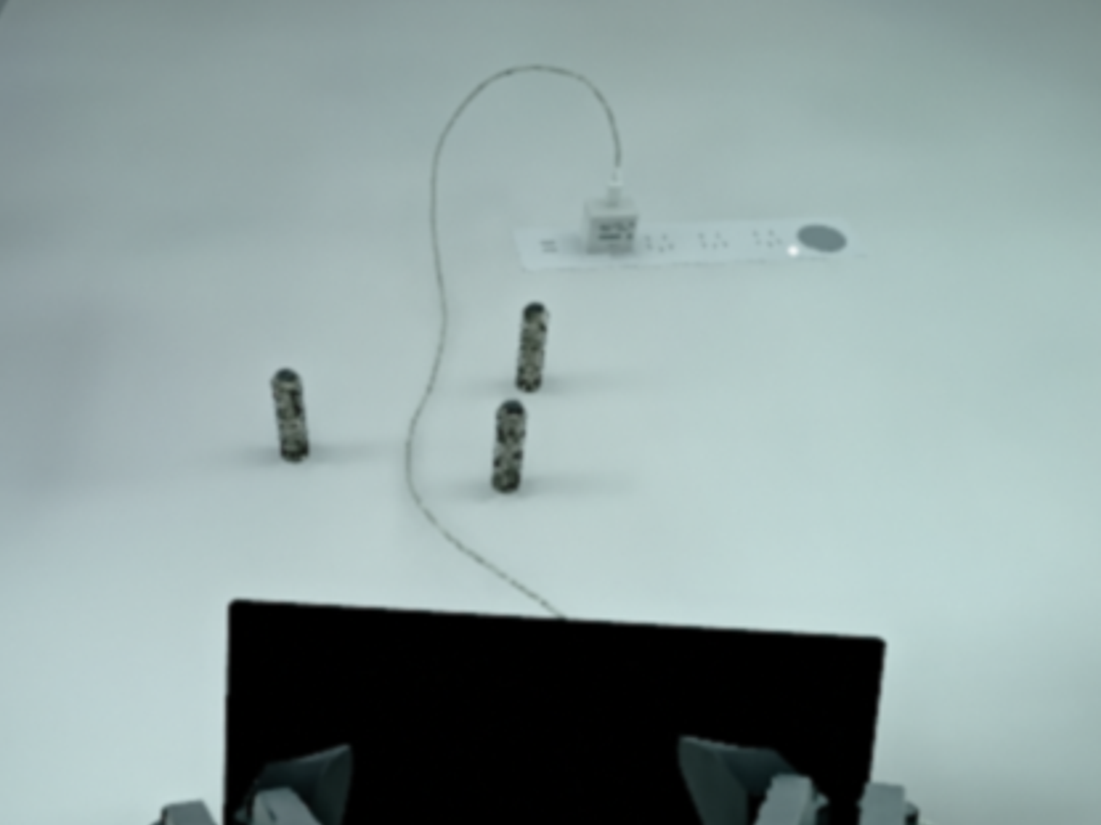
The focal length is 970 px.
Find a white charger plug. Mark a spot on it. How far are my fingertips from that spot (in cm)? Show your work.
Where the fingertips would meet: pixel (513, 742), depth ≈ 23.2 cm
White charger plug: pixel (600, 226), depth ≈ 69.7 cm
Ahead = object depth − fingertip depth = 69.7 − 23.2 = 46.5 cm
Right of the fingertips ≈ 8.5 cm
Down from the fingertips ≈ -26.4 cm
Straight-line distance = √(ahead² + right² + down²) = √(46.5² + 8.5² + (-26.4)²) = 54.1 cm
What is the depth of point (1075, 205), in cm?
79.3
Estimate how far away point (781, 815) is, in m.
0.136
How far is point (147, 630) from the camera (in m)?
0.473
